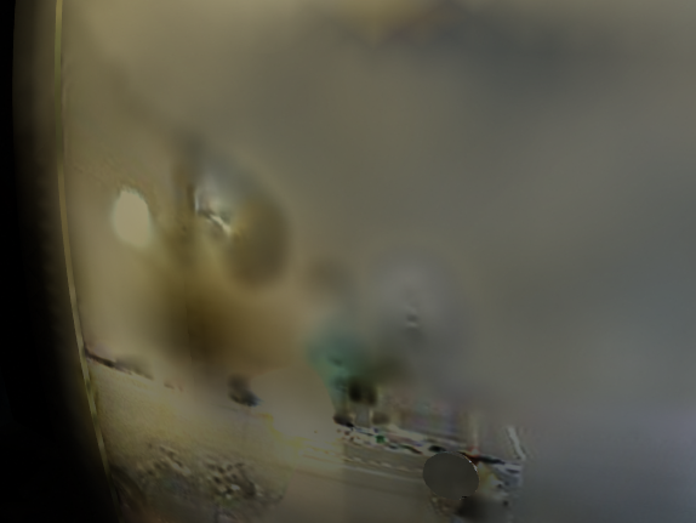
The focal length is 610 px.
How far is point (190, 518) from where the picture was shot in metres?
1.35

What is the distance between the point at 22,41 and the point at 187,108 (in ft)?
1.82

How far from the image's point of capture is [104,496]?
58.34 inches

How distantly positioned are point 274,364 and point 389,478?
29.9 centimetres

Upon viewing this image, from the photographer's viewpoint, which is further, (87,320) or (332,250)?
(87,320)

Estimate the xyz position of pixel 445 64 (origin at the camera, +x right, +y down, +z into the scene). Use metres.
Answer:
(0.141, -0.291, 0.856)

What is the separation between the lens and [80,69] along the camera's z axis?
3.803ft

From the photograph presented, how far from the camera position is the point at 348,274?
100.6 cm

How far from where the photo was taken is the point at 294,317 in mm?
1072

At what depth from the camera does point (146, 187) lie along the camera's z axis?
1146 millimetres

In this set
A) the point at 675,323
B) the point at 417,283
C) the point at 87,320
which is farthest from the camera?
the point at 87,320

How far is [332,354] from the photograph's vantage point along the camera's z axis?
105.8cm

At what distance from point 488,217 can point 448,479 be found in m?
0.48

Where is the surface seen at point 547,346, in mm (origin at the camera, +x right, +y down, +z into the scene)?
(306, 135, 898)

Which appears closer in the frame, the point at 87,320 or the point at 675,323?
the point at 675,323

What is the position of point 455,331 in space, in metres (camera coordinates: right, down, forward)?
(0.170, 0.114, 0.954)

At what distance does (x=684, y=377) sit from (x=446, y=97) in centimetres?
56.9

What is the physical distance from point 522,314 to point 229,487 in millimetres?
761

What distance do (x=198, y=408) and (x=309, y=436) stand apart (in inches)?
10.36

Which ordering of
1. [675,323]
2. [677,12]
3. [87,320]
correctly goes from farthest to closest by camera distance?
1. [87,320]
2. [675,323]
3. [677,12]

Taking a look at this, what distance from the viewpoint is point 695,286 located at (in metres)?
0.78

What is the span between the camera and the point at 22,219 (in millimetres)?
1344

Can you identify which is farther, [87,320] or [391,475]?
[87,320]
